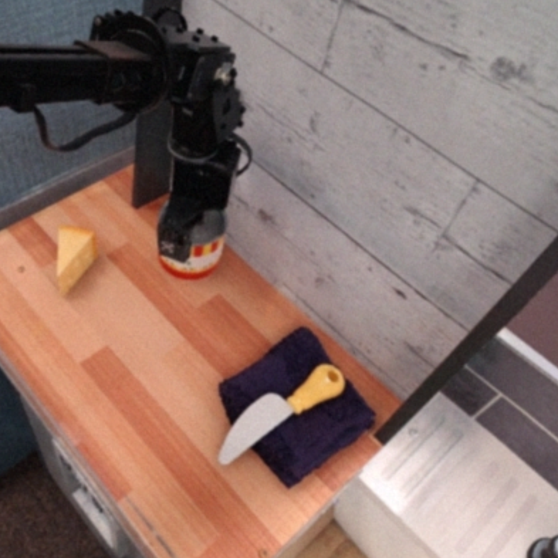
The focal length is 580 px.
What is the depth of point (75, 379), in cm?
49.3
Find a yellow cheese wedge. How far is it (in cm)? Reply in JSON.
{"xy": [70, 249], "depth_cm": 52.6}
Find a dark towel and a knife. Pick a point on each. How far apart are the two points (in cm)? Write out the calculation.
Dark towel: pixel (290, 462), depth ≈ 45.1 cm
Knife: pixel (317, 388), depth ≈ 47.4 cm
Gap in the image plane ≈ 6.0 cm
Depth gap = 47.4 - 45.1 = 2.3 cm
Distance = √(gap in the image plane² + depth gap²) = √(6.0² + 2.3²) = 6.4 cm
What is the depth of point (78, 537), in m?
0.915
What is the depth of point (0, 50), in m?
0.238
